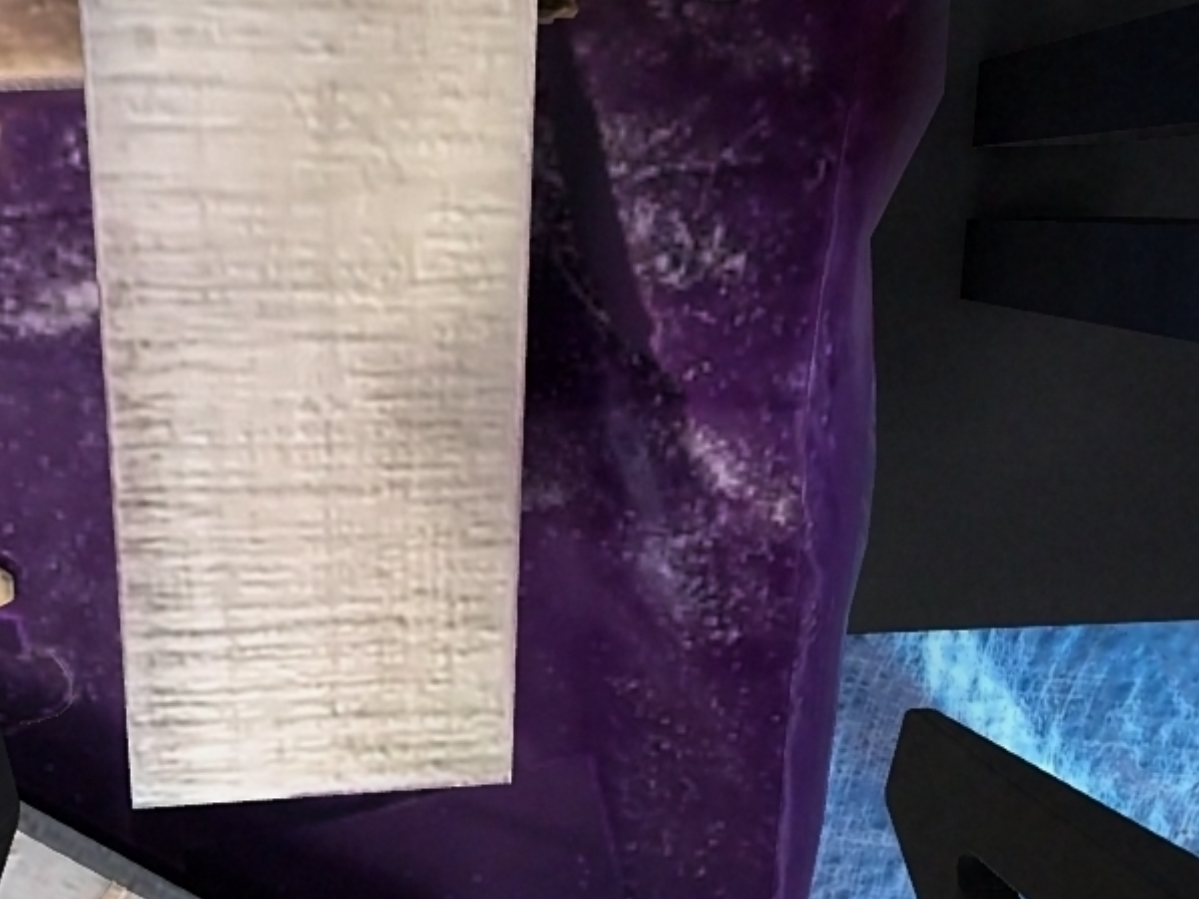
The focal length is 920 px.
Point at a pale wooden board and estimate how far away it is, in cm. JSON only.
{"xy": [319, 95], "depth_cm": 14.6}
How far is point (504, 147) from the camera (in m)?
0.149
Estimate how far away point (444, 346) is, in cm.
15.6
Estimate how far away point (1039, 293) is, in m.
0.510
